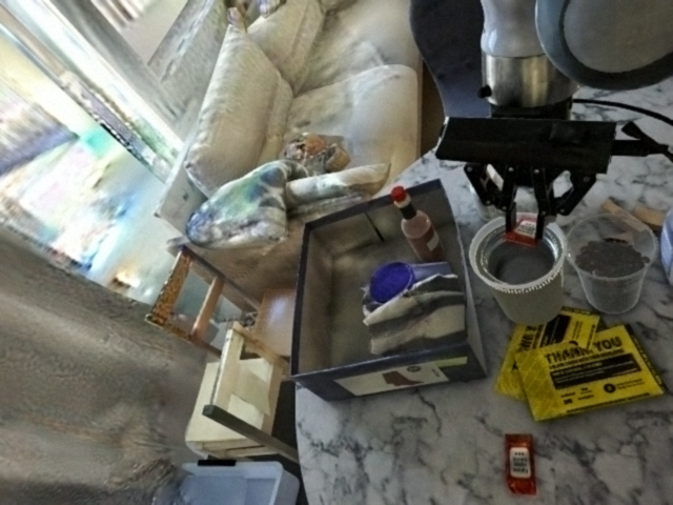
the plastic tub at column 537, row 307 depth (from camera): 0.589 meters.
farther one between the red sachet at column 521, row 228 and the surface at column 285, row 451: The surface at column 285, row 451.
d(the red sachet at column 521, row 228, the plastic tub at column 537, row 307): 0.121 meters.
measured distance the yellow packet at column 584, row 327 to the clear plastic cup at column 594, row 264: 0.121 meters.
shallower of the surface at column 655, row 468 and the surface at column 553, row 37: The surface at column 553, row 37.
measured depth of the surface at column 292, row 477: 1.443 meters.
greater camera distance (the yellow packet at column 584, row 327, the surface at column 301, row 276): The surface at column 301, row 276.
